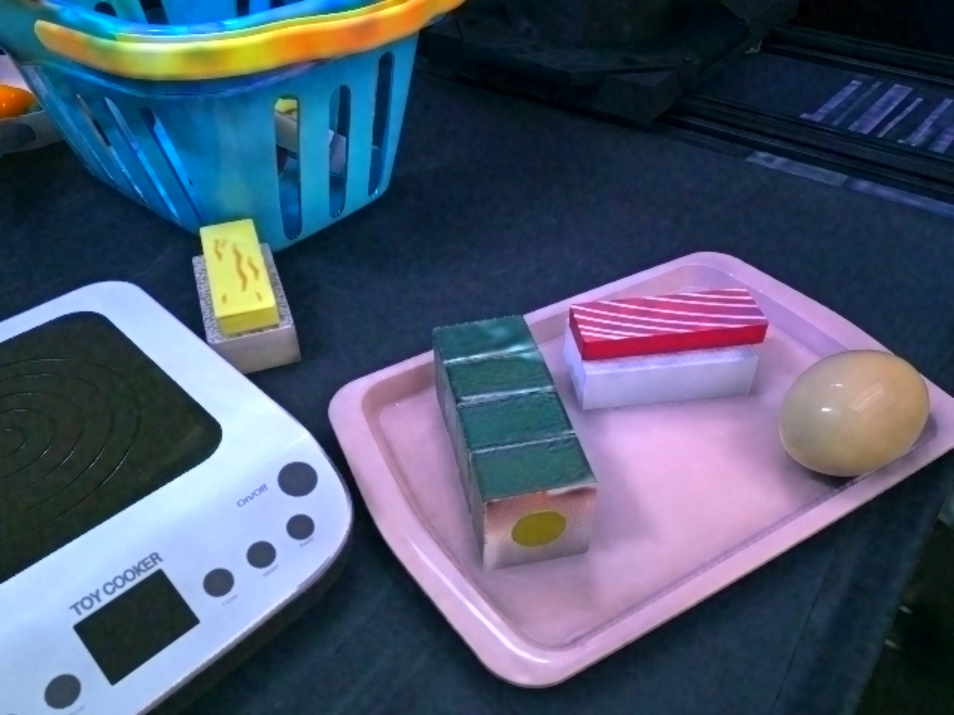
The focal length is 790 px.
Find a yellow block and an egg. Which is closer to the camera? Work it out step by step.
Yellow block: at (242, 256), depth ≈ 35.8 cm
Egg: at (869, 423), depth ≈ 26.8 cm
Comparison: 26.8 < 35.8
Closer to the camera: egg
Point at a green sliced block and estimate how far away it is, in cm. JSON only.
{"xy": [465, 391], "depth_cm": 27.8}
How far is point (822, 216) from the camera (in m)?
0.444
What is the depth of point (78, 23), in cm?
31.6
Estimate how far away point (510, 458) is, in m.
0.254
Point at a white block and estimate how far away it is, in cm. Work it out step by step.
Position in the image: (720, 370)
Edges: (566, 362), (749, 389)
Size in pixels = √((749 − 566)² + (389 − 362)²) = 185 px
True size ≈ 7.6 cm
Distance = focal length × true size / size in pixels = 790 × 7.6 / 185 = 32.5 cm
